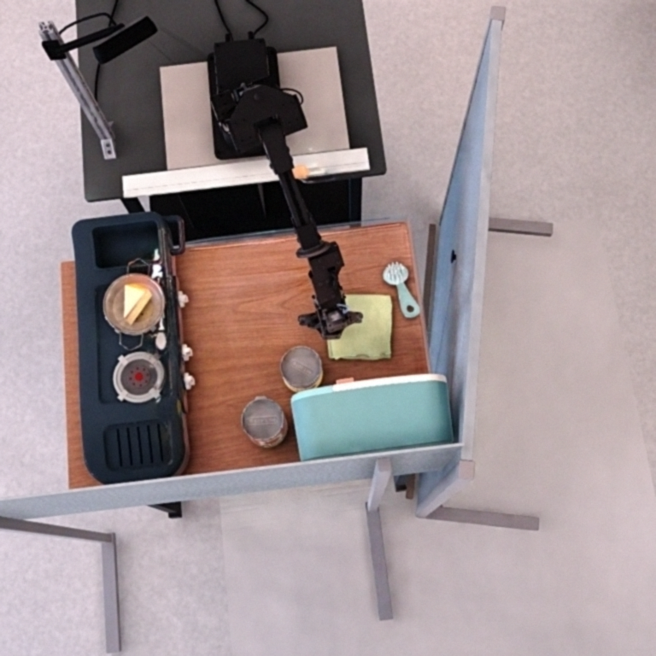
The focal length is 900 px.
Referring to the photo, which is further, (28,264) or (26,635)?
(28,264)

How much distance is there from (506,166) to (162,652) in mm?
1431

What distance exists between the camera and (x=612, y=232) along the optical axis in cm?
223.3

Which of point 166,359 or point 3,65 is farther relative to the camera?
point 3,65

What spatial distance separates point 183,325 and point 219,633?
0.861 metres

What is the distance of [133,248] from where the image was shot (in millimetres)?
1514

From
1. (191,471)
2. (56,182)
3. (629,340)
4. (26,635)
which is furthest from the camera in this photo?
(56,182)

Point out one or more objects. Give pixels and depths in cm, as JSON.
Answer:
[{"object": "teal brush", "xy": [392, 272], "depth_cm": 147.8}, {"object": "tomato sauce can", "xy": [270, 433], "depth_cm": 136.5}, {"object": "yellow cheese wedge", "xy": [139, 294], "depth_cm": 140.9}]

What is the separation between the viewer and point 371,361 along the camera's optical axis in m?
1.466

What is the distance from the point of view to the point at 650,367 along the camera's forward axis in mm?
2141

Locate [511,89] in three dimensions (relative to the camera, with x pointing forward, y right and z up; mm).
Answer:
(2346, 479, 625)

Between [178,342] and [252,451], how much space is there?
21.2 centimetres

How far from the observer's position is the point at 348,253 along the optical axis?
1517 mm

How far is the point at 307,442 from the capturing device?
1287 mm

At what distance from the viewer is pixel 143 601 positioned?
2030 millimetres

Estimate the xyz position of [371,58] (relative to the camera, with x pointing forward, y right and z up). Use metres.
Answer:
(2.381, 0.117, 0.716)

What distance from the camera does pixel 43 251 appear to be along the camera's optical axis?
226.1 centimetres

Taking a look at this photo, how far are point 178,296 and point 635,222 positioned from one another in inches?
50.83
